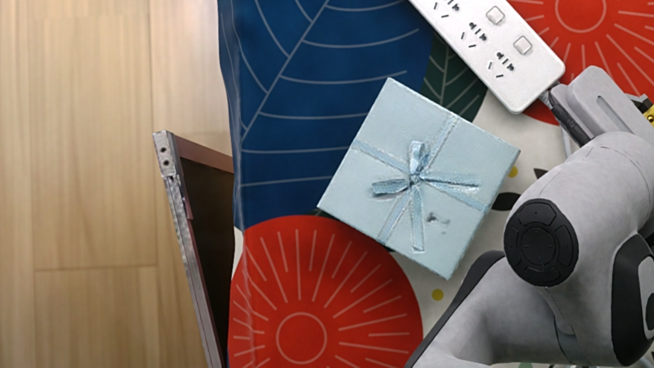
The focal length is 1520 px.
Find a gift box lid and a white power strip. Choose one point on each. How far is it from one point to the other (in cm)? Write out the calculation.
Gift box lid: at (431, 174), depth ≈ 150.7 cm
White power strip: at (458, 10), depth ≈ 156.7 cm
Difference in the image plane ≈ 16.7 cm
Depth difference = 156.7 − 150.7 = 6.0 cm
Straight-line distance = √(difference in the image plane² + depth difference²) = √(16.7² + 6.0²) = 17.7 cm
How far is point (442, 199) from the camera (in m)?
1.507
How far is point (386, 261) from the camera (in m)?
1.577
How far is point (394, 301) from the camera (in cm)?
157.2
